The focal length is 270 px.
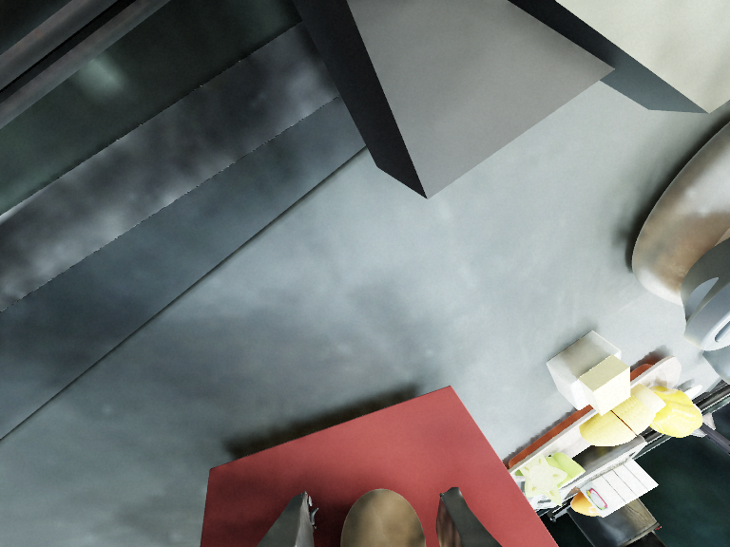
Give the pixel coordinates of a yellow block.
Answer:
(616, 374)

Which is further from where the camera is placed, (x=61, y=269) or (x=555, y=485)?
(x=555, y=485)

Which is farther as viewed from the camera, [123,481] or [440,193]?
[123,481]

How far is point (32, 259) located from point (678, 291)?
232 mm

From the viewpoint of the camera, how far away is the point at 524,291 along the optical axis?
0.428 ft

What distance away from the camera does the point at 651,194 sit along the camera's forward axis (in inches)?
4.76

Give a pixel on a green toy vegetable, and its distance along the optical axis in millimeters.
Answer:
[548,475], 296 millimeters

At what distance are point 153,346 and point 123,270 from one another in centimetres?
2.7

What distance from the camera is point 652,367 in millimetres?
253

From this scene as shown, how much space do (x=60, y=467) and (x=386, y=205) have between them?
14.8cm

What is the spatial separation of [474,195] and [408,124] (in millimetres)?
64

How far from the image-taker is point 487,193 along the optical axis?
91 mm

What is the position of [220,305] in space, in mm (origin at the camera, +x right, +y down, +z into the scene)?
(-44, 10, 81)

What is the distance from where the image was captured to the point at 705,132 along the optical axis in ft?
0.361

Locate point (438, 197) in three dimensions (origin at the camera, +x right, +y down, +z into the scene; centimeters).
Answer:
(2.4, -2.4, 8.5)

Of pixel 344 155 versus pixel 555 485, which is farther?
pixel 555 485

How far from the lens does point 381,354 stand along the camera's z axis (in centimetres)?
12.1

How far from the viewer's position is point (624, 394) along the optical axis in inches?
7.47

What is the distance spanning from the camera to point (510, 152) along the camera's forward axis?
3.34 inches
